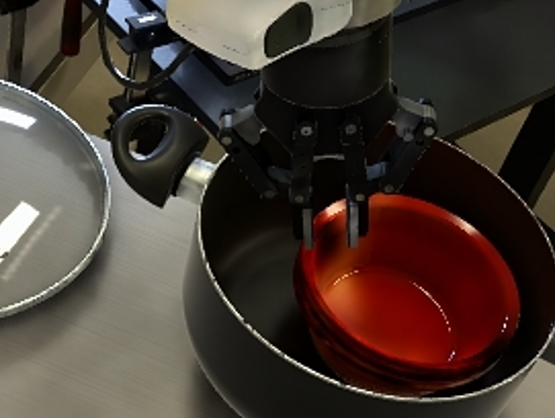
What's the camera's distance to the spot at column 117, row 183?
Answer: Approximately 89.3 cm.
Are the camera and the spot at column 410, row 369 separated by more than 52 cm? (Y/N)
Answer: Y.
Does the gap between the lens and the spot at column 506, row 310 exceed 30 cm? (Y/N)
Answer: Y.
